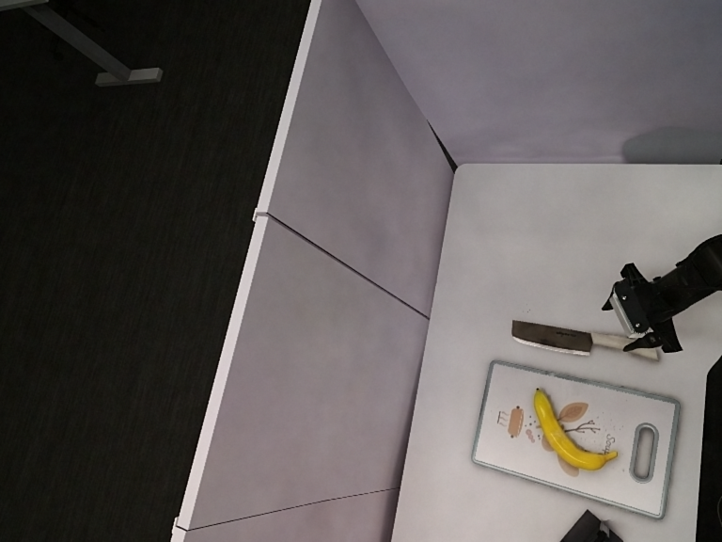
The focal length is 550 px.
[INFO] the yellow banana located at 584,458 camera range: 42 in.
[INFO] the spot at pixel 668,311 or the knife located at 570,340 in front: The spot at pixel 668,311.
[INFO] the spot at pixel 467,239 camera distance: 52 in.
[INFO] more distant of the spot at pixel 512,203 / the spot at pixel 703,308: The spot at pixel 512,203.
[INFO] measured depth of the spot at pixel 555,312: 47 in.
